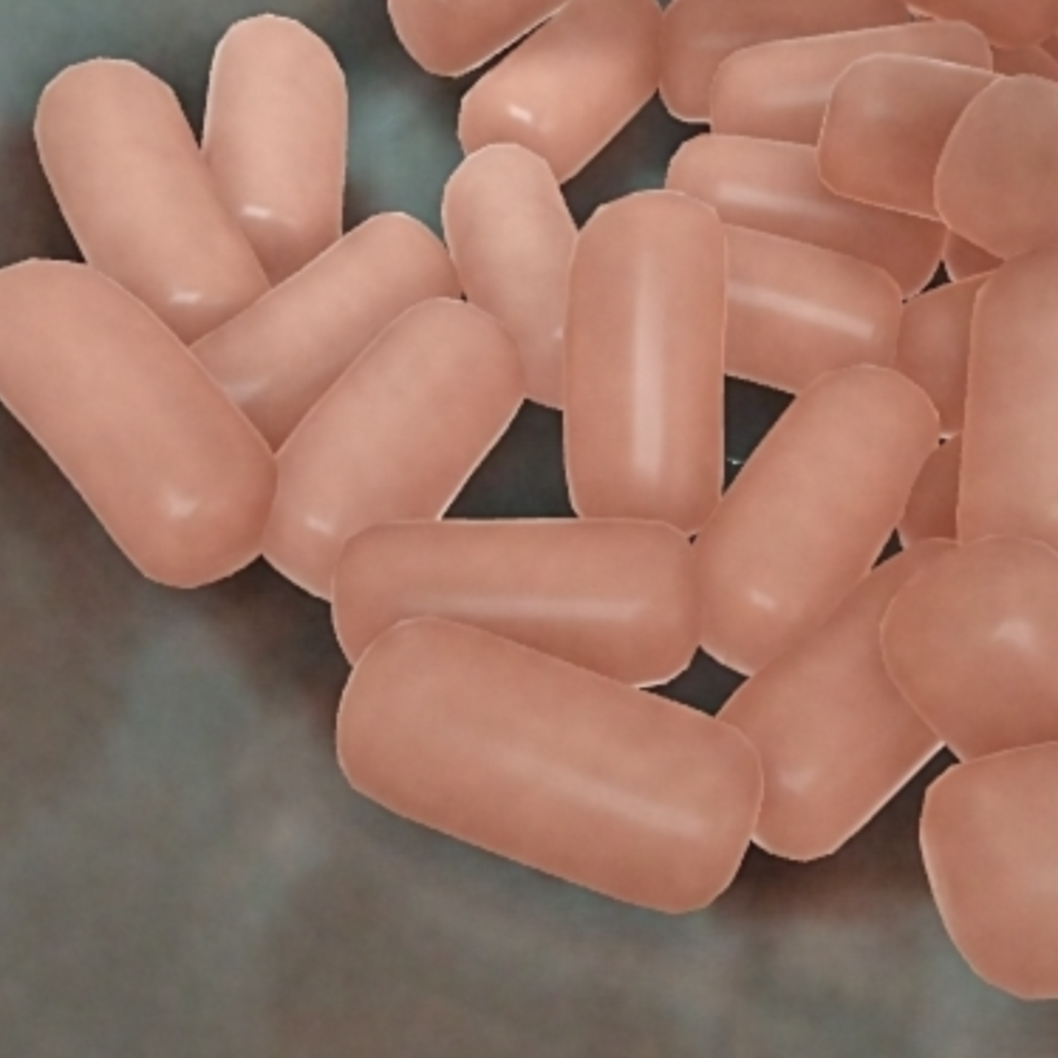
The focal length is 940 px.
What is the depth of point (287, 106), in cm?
12.6
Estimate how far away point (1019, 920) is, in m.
0.066
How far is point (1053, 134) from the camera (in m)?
0.095
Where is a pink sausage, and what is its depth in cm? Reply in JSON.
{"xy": [182, 485], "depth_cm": 9.3}
